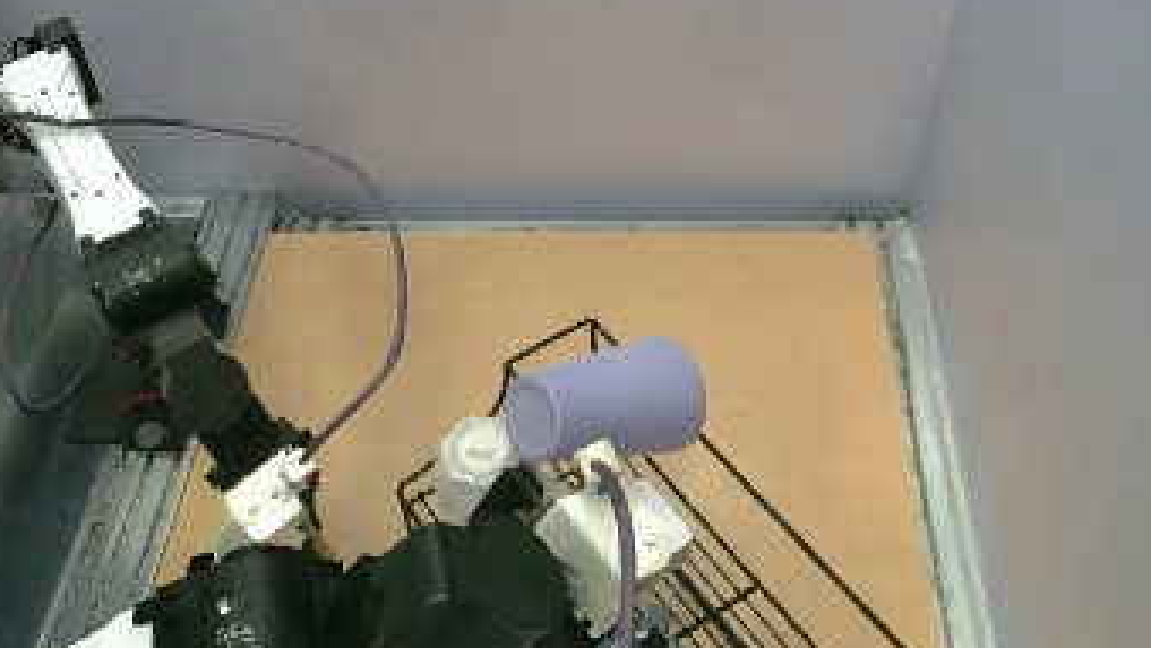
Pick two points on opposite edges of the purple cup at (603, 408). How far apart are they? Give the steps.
Real size ≈ 14.6 cm
Opposite edges: (506, 433), (702, 384)
Apparent size = √((702 - 506)² + (433 - 384)²) = 202 px
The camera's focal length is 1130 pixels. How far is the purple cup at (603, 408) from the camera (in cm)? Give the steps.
Distance from the camera = focal length · real size / apparent size = 1130 · 14.6 / 202 = 81.7 cm
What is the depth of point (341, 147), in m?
1.35
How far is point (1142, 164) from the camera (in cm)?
67.9
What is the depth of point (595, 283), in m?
1.26
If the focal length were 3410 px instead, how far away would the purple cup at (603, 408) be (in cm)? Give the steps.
Distance from the camera = focal length · real size / apparent size = 3410 · 14.6 / 202 = 246.5 cm
